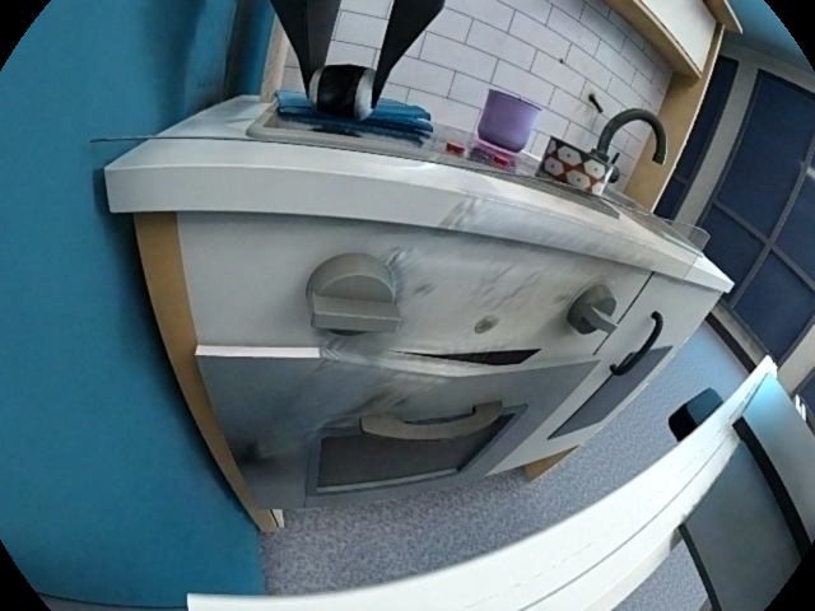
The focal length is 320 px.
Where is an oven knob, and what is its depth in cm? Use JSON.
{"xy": [338, 304], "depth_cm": 13.4}
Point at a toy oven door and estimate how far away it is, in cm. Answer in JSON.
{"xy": [409, 433], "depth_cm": 22.0}
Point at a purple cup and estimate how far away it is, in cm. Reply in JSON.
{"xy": [510, 126], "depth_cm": 22.9}
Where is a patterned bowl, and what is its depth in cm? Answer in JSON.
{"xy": [595, 176], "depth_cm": 21.9}
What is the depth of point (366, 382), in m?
0.194
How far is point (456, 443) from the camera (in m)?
0.324
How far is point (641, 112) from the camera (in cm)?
33.6
